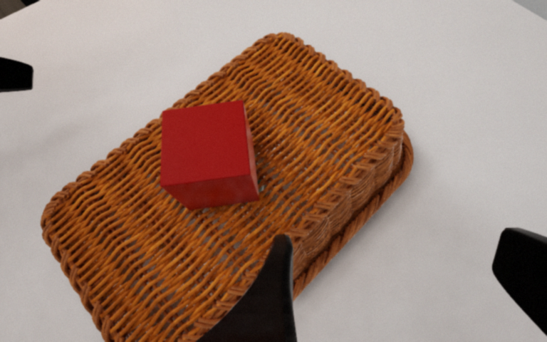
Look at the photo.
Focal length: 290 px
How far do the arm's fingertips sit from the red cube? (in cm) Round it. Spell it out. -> eleven centimetres
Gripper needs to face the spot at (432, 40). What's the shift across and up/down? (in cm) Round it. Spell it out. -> right: thirteen centimetres, up: nine centimetres
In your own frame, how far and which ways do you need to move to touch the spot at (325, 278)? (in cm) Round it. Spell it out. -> left: one centimetre, down: nine centimetres, forward: nine centimetres
